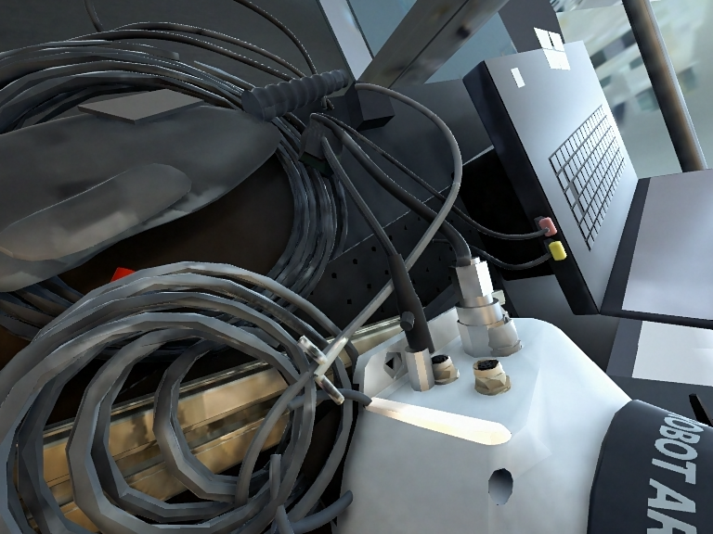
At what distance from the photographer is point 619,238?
0.351 m

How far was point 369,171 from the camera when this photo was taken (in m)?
0.204

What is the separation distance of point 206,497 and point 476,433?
0.375 feet

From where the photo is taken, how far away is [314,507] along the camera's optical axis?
0.439 ft

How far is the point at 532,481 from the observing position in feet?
0.302

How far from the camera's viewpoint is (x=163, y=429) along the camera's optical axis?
0.361 feet

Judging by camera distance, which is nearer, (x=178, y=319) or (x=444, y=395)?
(x=178, y=319)

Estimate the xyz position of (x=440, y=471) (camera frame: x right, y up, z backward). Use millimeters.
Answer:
(34, -83, -110)

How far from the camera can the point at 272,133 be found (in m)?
0.189

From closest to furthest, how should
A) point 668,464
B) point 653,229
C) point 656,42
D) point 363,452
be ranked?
point 668,464 < point 363,452 < point 653,229 < point 656,42

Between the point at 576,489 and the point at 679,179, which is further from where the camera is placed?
the point at 679,179

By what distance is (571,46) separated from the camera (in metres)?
0.395

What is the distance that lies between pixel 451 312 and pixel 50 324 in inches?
8.59

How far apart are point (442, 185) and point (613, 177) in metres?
0.258

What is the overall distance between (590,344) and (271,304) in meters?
0.624

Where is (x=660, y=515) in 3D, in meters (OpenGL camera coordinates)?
(0.080, -0.066, -0.072)

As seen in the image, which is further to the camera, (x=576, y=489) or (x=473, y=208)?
(x=473, y=208)

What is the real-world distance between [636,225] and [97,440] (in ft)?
1.807

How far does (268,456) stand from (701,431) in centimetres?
20.3

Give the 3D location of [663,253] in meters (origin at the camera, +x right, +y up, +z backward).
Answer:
(0.337, 0.015, -0.299)

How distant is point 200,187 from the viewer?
0.154 metres

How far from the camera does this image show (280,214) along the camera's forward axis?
0.721 feet

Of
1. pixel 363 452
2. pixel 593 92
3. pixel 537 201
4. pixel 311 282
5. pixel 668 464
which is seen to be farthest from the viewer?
pixel 593 92
